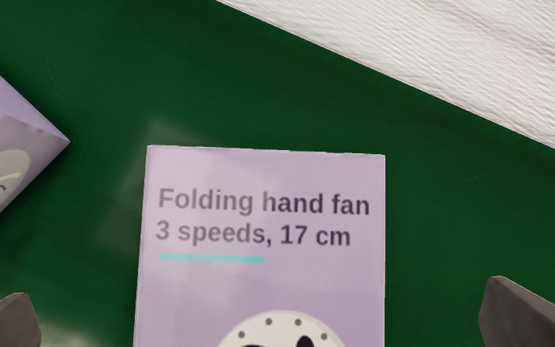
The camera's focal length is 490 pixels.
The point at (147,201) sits 157 mm from the camera.
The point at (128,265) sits 220 mm from the camera.
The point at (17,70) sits 224 mm from the camera.
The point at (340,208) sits 161 mm from the camera.
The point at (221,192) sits 159 mm from the camera.
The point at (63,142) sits 214 mm from the camera.
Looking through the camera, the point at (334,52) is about 234 mm away.
